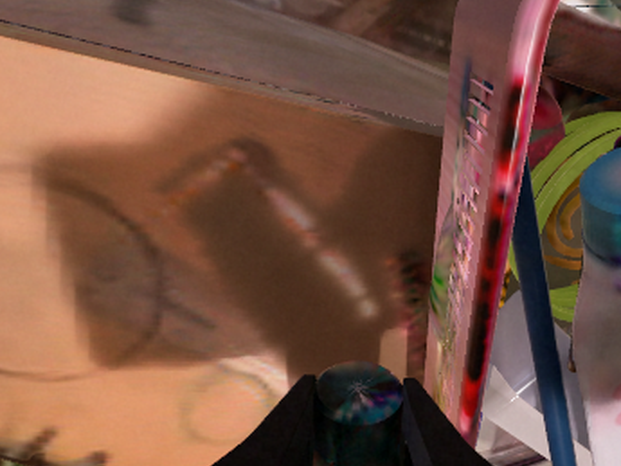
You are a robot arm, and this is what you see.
### How far is the brown cylinder seen at column 614, row 76 laterally from where the fingertips are? I need it in cm.
6.9 right

### How far is the green bangles seen at column 542, row 175 laterally from where the fingertips are? I need it in cm.
5.3 right

### How far is the blue pencil laterally from where the fingertips are? I need it in cm.
6.0 right

### how far do I still have to push forward to be even with the brown cylinder seen at column 614, row 76
I need it in cm. Number only.
5.6

